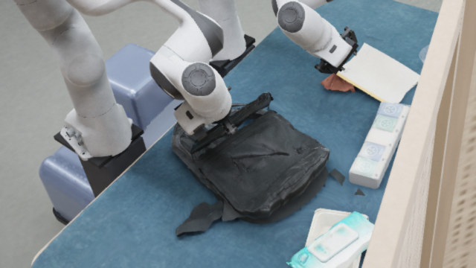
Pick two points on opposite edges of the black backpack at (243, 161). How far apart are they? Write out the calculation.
Real size ≈ 36.8 cm
Opposite edges: (189, 169), (327, 149)
Size in pixels = sqrt((327 - 189)^2 + (169 - 149)^2) = 139 px
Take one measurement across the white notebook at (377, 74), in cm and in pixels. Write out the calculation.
Real size ≈ 20.1 cm
Opposite edges: (351, 58), (407, 92)
Size in pixels = sqrt((407 - 351)^2 + (92 - 58)^2) = 66 px
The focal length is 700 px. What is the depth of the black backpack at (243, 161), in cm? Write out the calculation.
Distance from the camera = focal length * real size / size in pixels = 700 * 36.8 / 139 = 185.3 cm
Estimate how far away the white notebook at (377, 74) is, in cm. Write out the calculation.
Distance from the camera = focal length * real size / size in pixels = 700 * 20.1 / 66 = 213.2 cm
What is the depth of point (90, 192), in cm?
231.5
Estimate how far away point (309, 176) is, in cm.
171.5
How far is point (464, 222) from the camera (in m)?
0.96
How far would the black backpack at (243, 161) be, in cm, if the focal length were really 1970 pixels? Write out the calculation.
Distance from the camera = focal length * real size / size in pixels = 1970 * 36.8 / 139 = 521.6 cm
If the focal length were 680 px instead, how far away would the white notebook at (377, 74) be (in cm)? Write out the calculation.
Distance from the camera = focal length * real size / size in pixels = 680 * 20.1 / 66 = 207.1 cm
